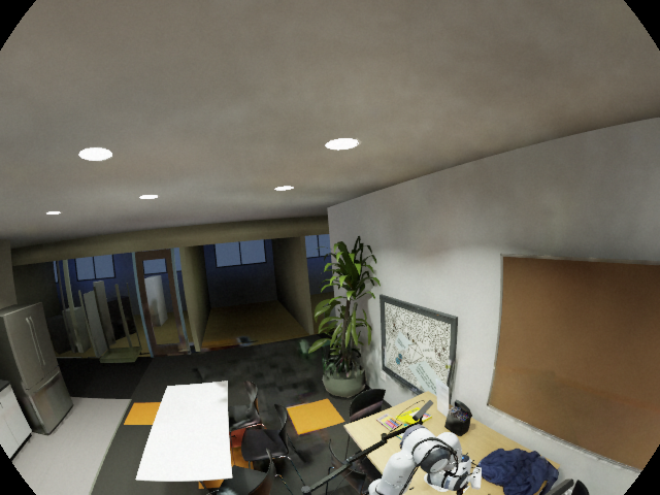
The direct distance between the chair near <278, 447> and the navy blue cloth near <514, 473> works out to 1.97 m.
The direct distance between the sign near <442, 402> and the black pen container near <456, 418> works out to 0.29 m.
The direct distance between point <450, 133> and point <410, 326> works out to 1.95 m.
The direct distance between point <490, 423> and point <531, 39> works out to 2.37 m.
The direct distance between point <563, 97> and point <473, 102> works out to 0.38 m.
